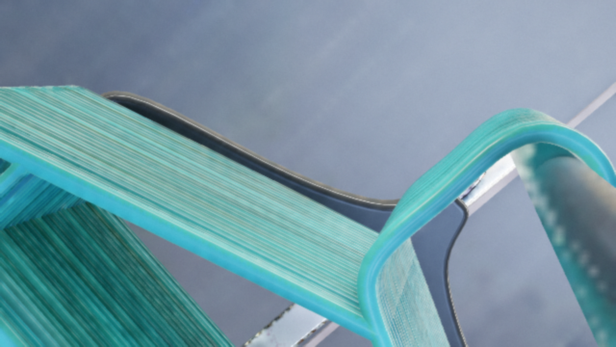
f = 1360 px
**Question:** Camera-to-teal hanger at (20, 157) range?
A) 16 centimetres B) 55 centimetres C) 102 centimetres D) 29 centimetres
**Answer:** B) 55 centimetres

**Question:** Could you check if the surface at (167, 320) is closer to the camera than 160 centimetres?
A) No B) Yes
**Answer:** B) Yes

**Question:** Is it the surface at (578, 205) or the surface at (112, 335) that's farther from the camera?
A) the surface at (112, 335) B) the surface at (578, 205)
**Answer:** A) the surface at (112, 335)

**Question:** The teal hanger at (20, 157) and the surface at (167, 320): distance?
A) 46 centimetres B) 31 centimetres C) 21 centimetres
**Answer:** C) 21 centimetres

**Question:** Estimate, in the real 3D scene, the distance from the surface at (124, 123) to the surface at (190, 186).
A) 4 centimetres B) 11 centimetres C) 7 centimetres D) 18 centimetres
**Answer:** B) 11 centimetres

